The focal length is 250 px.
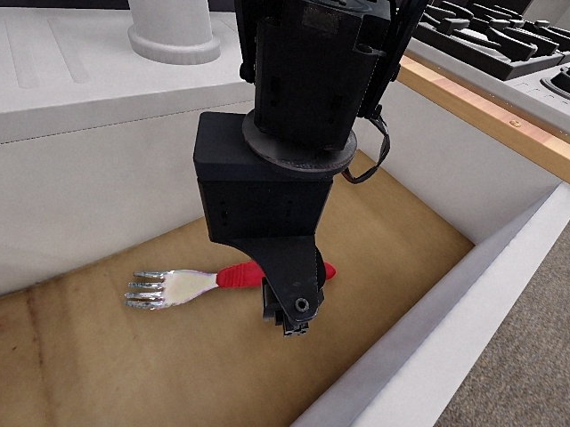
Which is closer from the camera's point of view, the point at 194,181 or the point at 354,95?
the point at 354,95

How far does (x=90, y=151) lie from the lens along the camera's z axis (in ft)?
0.416

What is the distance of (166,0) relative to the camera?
4.96 inches

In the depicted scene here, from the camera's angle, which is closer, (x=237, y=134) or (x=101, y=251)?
(x=237, y=134)

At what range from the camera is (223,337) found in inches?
6.02

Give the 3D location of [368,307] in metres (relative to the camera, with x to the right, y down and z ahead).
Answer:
(0.058, 0.065, 0.166)

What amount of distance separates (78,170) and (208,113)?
85mm

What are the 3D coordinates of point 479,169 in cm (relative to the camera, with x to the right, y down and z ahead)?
(15.1, -3.4, 17.9)

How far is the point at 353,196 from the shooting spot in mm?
227

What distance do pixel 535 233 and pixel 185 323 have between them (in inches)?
7.69

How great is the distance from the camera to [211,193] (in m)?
0.084

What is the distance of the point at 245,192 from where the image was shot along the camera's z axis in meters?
0.086

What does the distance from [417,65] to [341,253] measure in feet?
0.573

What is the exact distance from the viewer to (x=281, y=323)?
0.112 metres

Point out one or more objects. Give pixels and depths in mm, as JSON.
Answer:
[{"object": "red handled fork", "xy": [230, 277], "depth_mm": 165}]

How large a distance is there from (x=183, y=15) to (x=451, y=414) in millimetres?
741

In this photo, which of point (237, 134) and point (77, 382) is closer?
point (237, 134)

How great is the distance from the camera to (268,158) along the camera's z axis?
7.4 centimetres
